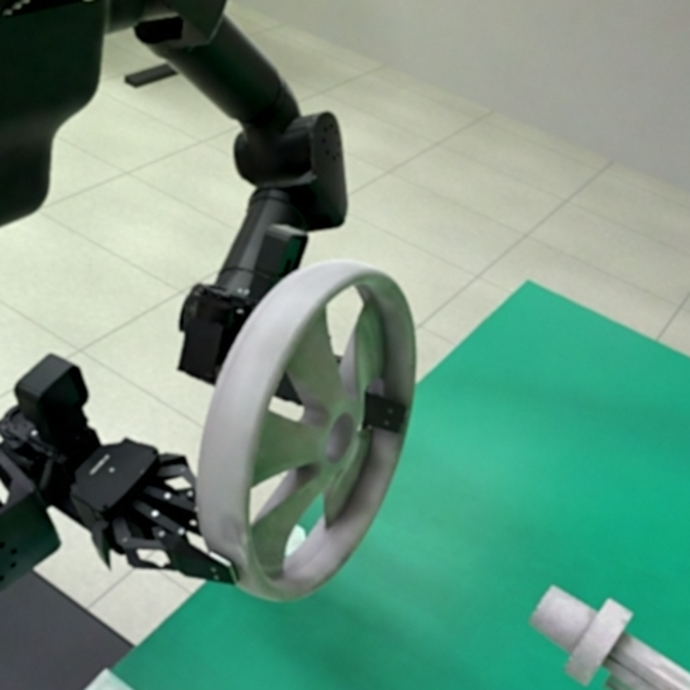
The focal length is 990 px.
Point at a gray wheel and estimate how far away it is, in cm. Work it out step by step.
Location: (263, 443)
Edges: (250, 593), (360, 262)
Span in the image = √((360 − 250)² + (593 − 262)²) = 349 px
Actual span ≈ 27.5 cm
Distance from the camera = focal length × actual span / span in the image = 990 × 27.5 / 349 = 78.0 cm
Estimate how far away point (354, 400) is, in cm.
83.9
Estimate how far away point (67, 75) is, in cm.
90.7
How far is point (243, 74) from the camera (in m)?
1.119
